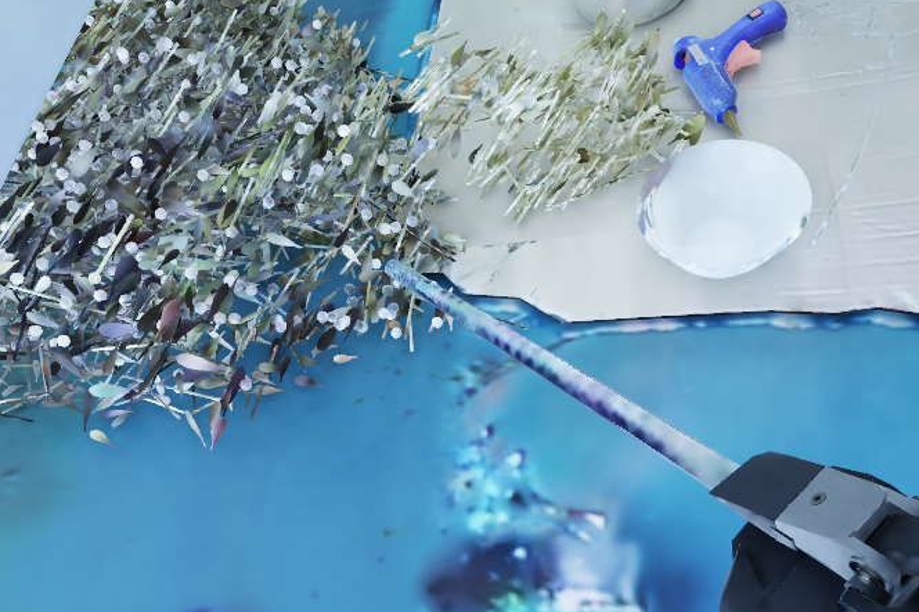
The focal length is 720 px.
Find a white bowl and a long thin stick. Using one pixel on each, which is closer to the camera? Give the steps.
White bowl: at (741, 189), depth ≈ 55.9 cm
Long thin stick: at (712, 467), depth ≈ 22.8 cm
Comparison: 22.8 < 55.9
Answer: long thin stick
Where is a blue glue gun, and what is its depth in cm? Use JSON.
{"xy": [720, 53], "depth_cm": 62.7}
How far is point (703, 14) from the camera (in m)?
0.687
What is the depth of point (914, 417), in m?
0.470
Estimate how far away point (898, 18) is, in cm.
61.5
